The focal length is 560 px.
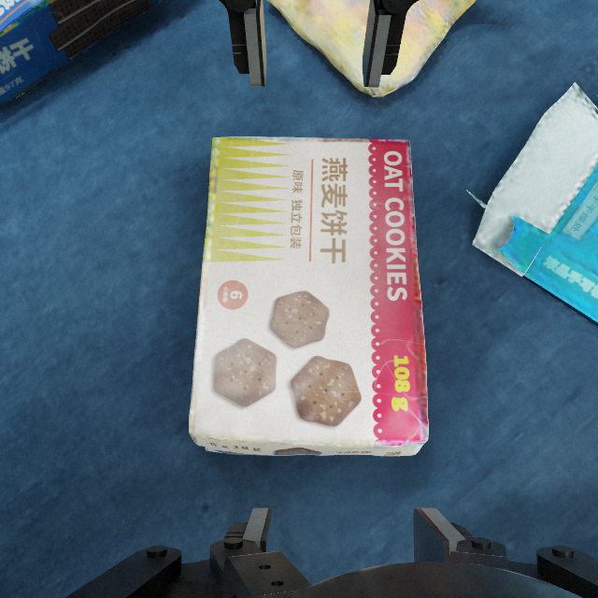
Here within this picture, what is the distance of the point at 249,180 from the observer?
10.67 inches

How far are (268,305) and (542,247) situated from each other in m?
0.16

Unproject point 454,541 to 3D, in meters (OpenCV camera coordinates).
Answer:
(0.042, 0.065, 0.150)

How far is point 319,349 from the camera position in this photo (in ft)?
0.80

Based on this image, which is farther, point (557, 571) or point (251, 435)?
point (251, 435)

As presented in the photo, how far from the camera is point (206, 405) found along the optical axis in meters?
0.23

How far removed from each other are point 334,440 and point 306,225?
100 millimetres

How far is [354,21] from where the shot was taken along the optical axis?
341 millimetres

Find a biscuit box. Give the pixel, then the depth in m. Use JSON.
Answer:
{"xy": [294, 280], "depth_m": 0.255}

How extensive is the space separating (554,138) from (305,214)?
0.550 feet

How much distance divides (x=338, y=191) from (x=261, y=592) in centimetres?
19.9

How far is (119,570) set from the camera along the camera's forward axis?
0.416ft

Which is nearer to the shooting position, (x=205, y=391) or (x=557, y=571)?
(x=557, y=571)

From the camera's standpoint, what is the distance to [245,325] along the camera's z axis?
0.25 meters

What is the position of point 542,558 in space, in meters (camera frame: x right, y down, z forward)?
(0.059, 0.063, 0.135)

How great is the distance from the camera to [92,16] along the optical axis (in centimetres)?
34.1

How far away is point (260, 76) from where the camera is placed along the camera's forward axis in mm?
255

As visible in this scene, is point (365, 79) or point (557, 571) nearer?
point (557, 571)
